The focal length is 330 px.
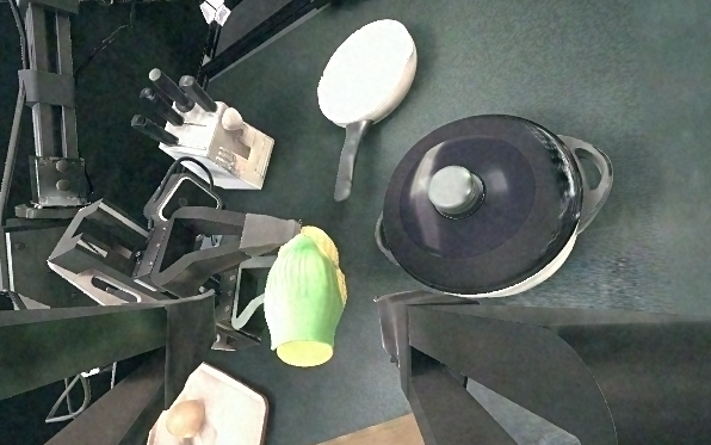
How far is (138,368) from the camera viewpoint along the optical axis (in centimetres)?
7.4

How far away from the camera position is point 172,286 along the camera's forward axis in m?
0.166

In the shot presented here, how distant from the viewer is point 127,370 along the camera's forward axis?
72 mm

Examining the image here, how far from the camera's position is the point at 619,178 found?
228 mm

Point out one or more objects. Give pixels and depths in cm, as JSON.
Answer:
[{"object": "toy corn", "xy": [304, 263], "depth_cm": 14.8}, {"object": "black-handled knife", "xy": [165, 138], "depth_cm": 34.9}, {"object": "white pot", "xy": [588, 149], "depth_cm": 19.7}, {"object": "cookware", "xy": [483, 173], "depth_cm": 20.5}, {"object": "white pan", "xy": [363, 84], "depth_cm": 39.2}]

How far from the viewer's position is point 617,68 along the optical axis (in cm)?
24.7

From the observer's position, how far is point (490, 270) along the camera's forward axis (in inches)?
7.42

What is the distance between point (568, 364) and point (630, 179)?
253 millimetres

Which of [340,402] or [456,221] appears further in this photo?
[340,402]

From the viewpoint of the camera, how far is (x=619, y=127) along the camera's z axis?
237 millimetres

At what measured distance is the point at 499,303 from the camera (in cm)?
24.7

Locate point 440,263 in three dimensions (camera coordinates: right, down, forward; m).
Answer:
(0.050, 0.025, 0.204)

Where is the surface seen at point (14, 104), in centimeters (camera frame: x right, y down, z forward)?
(-49.0, -16.9, 44.0)

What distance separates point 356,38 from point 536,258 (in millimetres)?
322

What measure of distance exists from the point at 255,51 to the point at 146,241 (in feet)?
1.674

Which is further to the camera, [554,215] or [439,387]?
[554,215]

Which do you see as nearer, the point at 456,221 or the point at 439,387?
the point at 439,387

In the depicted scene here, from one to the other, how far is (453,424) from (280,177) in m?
0.405
